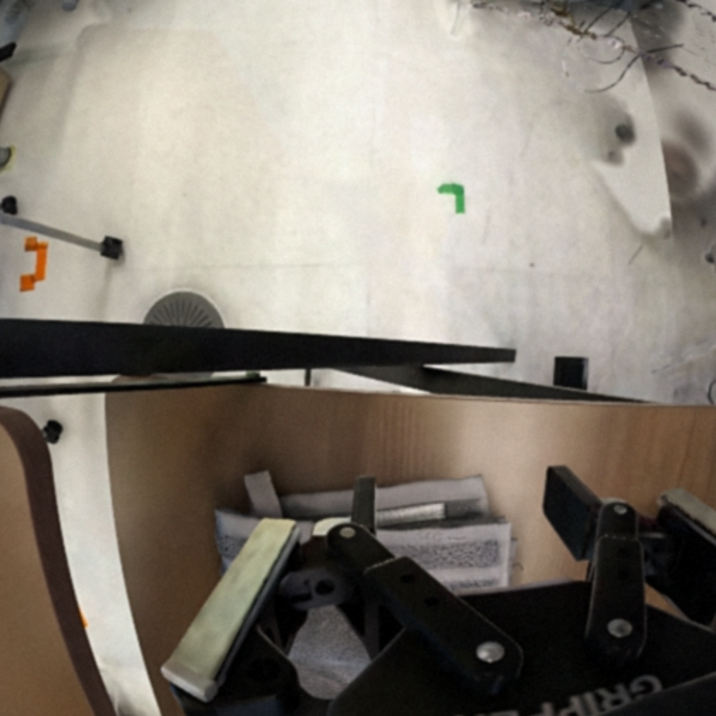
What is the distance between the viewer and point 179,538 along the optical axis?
236 mm

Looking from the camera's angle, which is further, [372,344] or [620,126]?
[620,126]

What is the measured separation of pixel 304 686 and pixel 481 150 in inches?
41.71

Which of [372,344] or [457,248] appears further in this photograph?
[457,248]

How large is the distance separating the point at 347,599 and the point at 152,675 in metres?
0.283

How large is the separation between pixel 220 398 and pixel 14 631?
166 millimetres

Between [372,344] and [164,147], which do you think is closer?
[372,344]

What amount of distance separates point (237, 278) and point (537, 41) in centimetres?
106.6

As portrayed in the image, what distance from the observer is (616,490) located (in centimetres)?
23.3

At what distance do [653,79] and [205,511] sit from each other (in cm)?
154.9

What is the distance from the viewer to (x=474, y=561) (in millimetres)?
216

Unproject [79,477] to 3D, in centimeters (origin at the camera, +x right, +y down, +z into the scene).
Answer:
(-76.9, 32.4, 96.2)

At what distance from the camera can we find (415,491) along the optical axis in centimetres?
23.0

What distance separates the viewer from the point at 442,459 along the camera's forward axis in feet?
0.762

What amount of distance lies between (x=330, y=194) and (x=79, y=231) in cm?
68.5

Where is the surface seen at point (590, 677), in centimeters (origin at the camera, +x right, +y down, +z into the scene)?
(4.1, 5.7, 5.2)

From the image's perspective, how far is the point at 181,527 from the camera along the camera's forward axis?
236mm

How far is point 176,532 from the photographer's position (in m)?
0.236

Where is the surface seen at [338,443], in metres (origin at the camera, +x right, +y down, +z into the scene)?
(-0.011, 0.048, 0.232)

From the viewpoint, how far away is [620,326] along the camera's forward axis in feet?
3.051

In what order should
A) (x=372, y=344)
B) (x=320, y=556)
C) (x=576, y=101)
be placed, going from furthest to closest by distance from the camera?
(x=576, y=101) → (x=372, y=344) → (x=320, y=556)

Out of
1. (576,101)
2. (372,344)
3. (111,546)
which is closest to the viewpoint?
(372,344)

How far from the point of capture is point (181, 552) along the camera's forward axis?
0.777 feet
